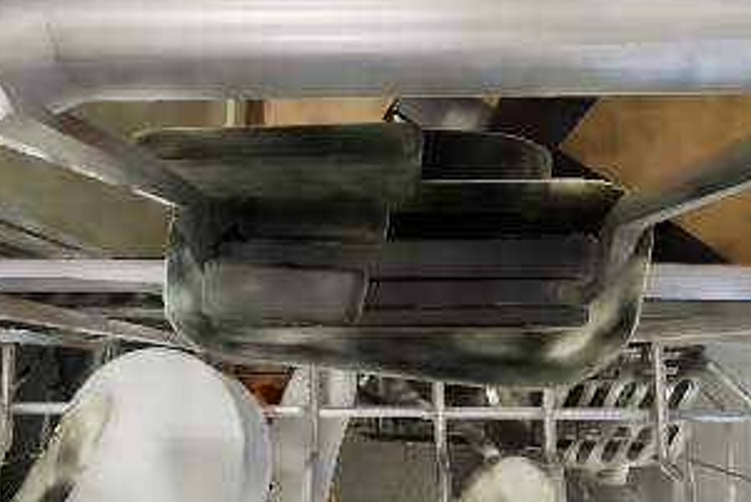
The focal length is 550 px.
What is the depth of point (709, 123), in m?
0.796
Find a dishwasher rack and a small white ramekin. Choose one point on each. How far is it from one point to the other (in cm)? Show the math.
Dishwasher rack: pixel (387, 260), depth ≈ 6.1 cm
Small white ramekin: pixel (170, 413), depth ≈ 17.4 cm
Difference across the image ≈ 7.1 cm
Depth difference = 17.4 - 6.1 = 11.3 cm
Straight-line distance = sqrt(difference across the image^2 + depth difference^2) = sqrt(7.1^2 + 11.3^2) = 13.3 cm
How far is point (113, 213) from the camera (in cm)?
37.0
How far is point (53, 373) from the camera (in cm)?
68.1
